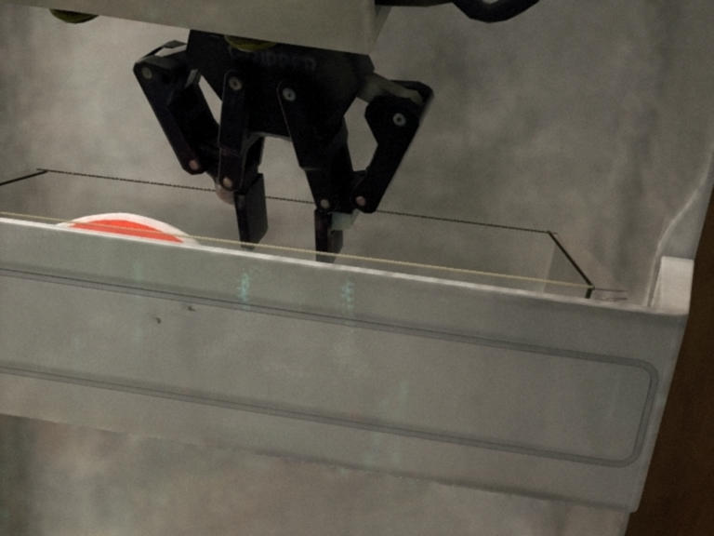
Is it point <687, 253> or point <548, 2> that's closer to the camera?
1: point <687, 253>
2: point <548, 2>
1
Which of point <673, 60> and point <539, 318> is at the front, depth-wise?
1: point <673, 60>
2: point <539, 318>
2
quick check: point <363, 292> or point <652, 126> closer to cam?
1: point <652, 126>
2: point <363, 292>
2
Point <477, 177> and point <548, 2>: distance?
1: 0.110 m
2: 0.062 m
1
Say whether point <477, 177> is located less than 0.3 m from the camera that shot this.
1: No
2: Yes
1
